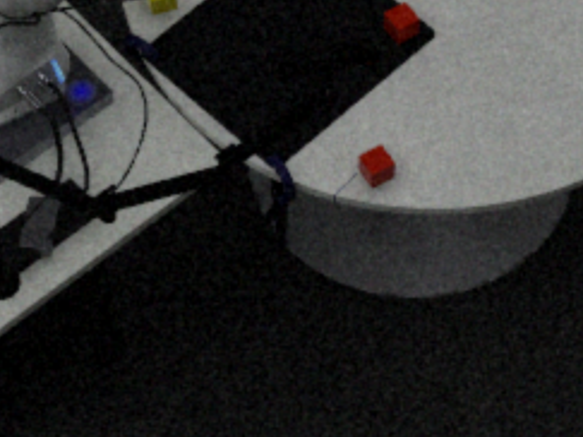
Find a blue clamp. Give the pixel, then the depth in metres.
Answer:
(279, 205), 4.152 metres

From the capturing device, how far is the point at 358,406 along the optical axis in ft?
15.564

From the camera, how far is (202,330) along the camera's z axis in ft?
15.874

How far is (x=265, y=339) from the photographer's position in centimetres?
482.5

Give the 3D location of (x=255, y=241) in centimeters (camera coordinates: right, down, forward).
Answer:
(-7.9, 5.0, 494.8)

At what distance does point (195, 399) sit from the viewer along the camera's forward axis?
4.755 metres

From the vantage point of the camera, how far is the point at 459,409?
4.739 metres

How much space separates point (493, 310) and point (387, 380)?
0.920 feet

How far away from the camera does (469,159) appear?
13.587ft

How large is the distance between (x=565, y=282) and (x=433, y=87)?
0.831 meters

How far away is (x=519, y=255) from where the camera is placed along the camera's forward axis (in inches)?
193.30

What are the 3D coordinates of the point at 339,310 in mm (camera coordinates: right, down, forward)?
(102, 197, 4859)

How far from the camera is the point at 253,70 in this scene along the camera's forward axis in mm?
4244
